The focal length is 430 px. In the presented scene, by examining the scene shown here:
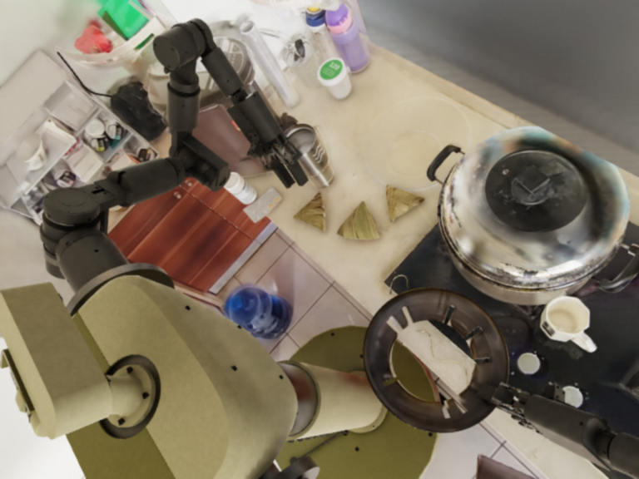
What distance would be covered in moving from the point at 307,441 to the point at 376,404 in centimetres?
30.1

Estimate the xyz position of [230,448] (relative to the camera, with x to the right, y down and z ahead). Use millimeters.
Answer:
(-90, 211, 431)

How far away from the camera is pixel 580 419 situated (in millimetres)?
555

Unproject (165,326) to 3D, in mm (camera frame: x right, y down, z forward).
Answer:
(-183, 103, 507)

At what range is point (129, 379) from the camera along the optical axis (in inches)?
18.99

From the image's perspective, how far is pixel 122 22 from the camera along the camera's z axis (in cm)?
118.8

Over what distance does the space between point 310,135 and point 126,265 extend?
2.025ft

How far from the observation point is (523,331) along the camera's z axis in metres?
0.907

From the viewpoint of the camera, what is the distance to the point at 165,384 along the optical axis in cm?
47.9

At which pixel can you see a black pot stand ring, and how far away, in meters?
(409, 408), 0.764 meters

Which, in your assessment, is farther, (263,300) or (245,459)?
(263,300)

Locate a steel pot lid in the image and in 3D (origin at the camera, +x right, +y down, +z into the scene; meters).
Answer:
(505, 183), at (0.316, -0.096, 0.726)

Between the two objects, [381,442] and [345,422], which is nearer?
[345,422]

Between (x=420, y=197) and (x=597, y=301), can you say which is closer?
(x=597, y=301)

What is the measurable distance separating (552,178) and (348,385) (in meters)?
0.675

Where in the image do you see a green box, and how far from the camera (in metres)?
(132, 20), 1.174 metres

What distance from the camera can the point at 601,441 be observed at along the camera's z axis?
54.7cm

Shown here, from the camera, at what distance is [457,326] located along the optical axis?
83.3cm

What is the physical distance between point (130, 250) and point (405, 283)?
1.054 metres

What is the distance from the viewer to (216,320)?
2.025 ft
